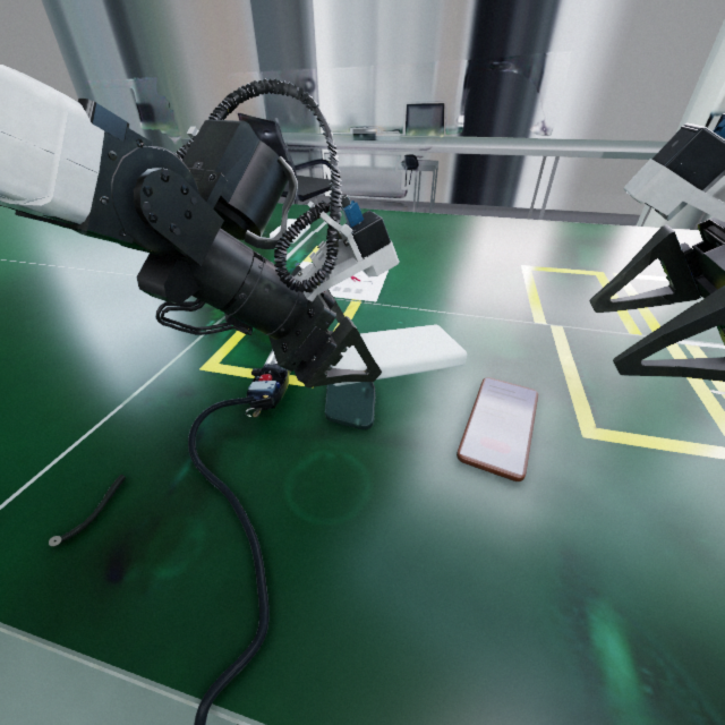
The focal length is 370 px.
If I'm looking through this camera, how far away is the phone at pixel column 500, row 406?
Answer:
Roughly 0.476 m.
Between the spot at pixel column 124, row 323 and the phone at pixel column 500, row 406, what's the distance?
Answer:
Roughly 0.644 m.
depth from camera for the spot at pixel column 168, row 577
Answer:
Roughly 0.322 m.
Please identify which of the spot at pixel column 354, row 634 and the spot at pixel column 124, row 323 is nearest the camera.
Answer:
The spot at pixel column 354, row 634.
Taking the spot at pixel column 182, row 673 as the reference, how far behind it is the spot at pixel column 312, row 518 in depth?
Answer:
Roughly 0.096 m.
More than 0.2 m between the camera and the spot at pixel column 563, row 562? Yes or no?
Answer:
Yes.
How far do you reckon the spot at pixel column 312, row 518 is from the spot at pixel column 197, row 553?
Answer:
Roughly 0.106 m.
